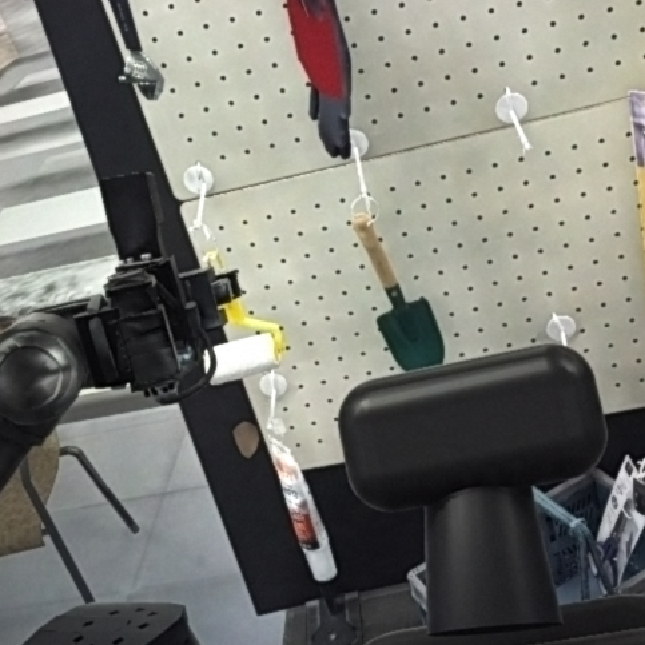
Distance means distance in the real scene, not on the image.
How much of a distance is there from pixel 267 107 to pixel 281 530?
640 millimetres

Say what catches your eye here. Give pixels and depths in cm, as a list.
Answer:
- trowel (414, 318): 122.0 cm
- white paint roller (255, 355): 123.2 cm

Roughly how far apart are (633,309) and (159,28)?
626 mm

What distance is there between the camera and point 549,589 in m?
0.61

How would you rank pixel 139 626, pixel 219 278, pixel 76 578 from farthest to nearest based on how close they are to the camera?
pixel 76 578, pixel 219 278, pixel 139 626

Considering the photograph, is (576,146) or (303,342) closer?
(576,146)

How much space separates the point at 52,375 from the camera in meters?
0.84

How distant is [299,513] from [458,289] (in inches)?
13.24

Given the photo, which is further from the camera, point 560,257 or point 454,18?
point 560,257

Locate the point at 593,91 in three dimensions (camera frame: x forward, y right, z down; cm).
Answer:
(116.2, 28.7, -24.4)

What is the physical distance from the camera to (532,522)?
24.34 inches

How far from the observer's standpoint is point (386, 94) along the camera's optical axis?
117.5 centimetres

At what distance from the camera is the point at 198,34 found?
3.790 ft

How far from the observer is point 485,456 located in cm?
60.8

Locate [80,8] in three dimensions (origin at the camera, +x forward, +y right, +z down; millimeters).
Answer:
(1201, -265, -344)

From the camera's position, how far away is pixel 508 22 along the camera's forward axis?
112.7 centimetres

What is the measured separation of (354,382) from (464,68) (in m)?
0.42

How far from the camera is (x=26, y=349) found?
0.83 meters
